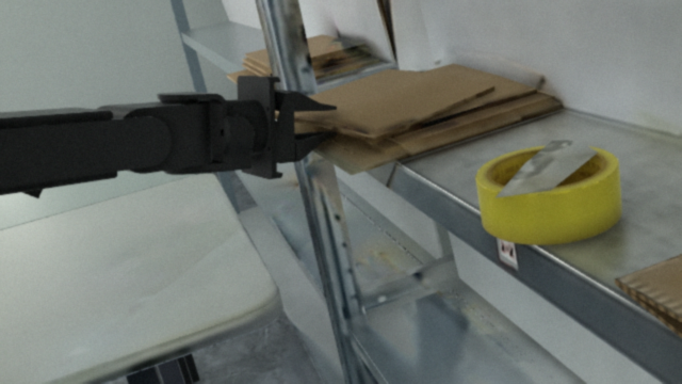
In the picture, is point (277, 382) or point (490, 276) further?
point (277, 382)

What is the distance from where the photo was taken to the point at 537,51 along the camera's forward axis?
73.0 centimetres

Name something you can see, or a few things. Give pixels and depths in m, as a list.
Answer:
- flat carton (396,108): 0.741 m
- tape scrap (566,160): 0.480 m

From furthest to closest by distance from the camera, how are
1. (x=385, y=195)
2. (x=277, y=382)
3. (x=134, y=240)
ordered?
(x=277, y=382)
(x=385, y=195)
(x=134, y=240)

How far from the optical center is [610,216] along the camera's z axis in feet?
1.475

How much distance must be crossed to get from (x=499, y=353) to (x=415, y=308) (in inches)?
8.10

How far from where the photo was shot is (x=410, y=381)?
3.309ft

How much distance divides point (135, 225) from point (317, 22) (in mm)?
663

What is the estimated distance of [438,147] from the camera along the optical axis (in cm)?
68.1

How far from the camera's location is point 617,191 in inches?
17.86

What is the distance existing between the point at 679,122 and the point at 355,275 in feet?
2.214

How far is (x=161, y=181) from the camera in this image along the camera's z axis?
4.233 ft

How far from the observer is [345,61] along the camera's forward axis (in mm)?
1220

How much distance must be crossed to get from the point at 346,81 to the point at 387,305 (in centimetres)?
41.0

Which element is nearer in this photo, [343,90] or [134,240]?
[343,90]

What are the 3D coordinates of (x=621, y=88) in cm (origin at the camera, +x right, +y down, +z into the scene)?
(25.3, -9.4, 61.8)

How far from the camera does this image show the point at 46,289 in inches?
36.04

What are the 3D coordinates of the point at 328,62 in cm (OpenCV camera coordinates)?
(-2.2, -23.2, 123.0)
